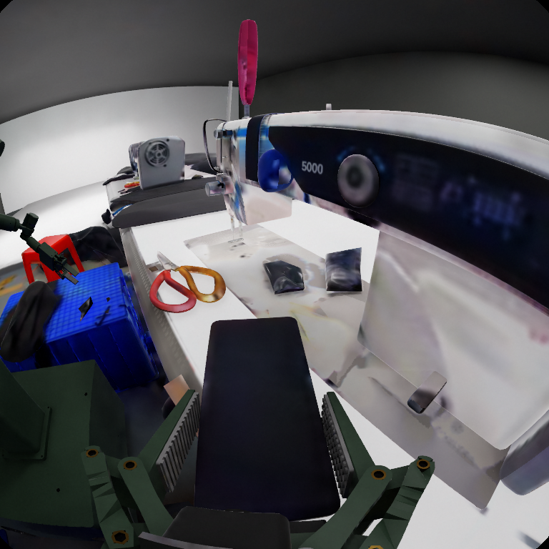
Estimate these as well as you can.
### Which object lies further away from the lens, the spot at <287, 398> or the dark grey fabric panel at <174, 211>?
Looks like the dark grey fabric panel at <174, 211>.

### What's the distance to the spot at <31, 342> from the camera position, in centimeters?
Close to 63.8 cm.

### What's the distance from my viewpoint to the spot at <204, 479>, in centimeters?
It's roughly 10.9 cm from the lens.

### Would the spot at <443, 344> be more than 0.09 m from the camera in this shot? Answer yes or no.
yes

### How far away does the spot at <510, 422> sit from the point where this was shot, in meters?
I'd estimate 0.124 m.

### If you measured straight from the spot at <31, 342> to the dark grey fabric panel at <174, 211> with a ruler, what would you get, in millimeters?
Looks like 744 mm.

